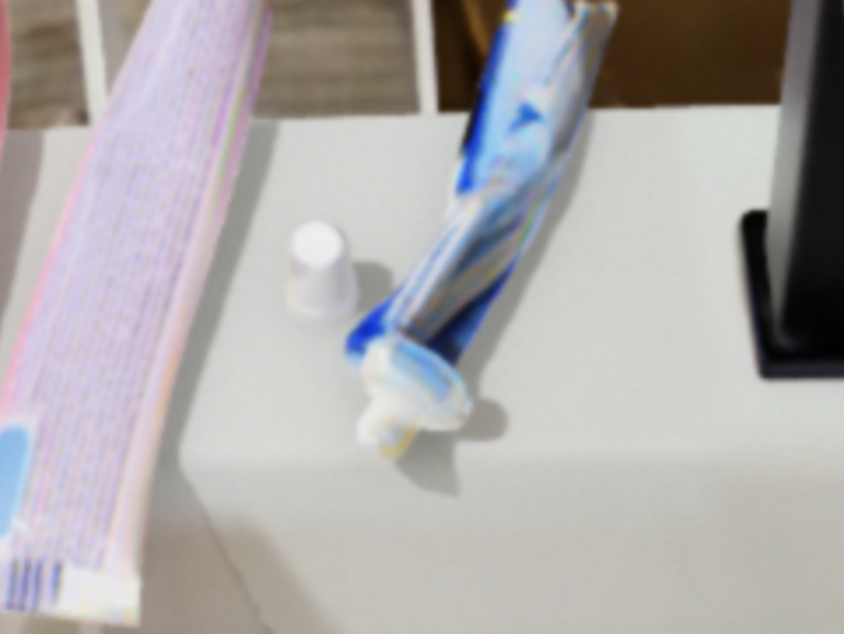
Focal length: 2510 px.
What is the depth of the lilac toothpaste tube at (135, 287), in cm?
53.3
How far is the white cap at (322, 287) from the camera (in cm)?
52.2
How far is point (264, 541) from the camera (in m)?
0.513
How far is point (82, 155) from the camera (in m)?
0.557
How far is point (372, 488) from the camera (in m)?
0.504
